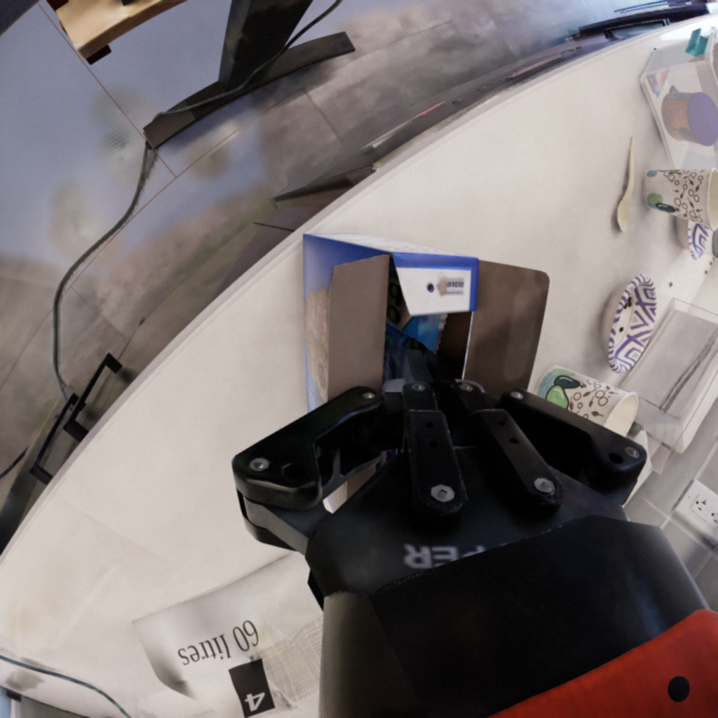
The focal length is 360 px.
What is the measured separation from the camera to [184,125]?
2.331ft

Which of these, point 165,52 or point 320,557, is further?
point 165,52

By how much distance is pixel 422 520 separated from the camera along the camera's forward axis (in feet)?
0.23

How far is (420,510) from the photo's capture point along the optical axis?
0.232 feet

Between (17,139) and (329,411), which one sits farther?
(17,139)

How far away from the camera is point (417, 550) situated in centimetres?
6.6

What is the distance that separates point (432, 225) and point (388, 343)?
143 mm

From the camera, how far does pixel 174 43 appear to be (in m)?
0.67

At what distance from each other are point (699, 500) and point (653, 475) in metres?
0.10

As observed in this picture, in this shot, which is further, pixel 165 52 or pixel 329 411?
pixel 165 52

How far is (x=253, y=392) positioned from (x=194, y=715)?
958mm

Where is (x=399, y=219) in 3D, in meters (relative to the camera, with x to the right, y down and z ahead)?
(0.031, -0.108, 0.264)

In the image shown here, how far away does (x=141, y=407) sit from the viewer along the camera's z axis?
242 millimetres

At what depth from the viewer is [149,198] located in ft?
2.77

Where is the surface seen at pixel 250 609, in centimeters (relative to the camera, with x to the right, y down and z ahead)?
(-12.1, 28.1, 32.3)

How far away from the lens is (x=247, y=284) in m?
0.24

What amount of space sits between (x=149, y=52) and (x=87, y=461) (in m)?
1.13
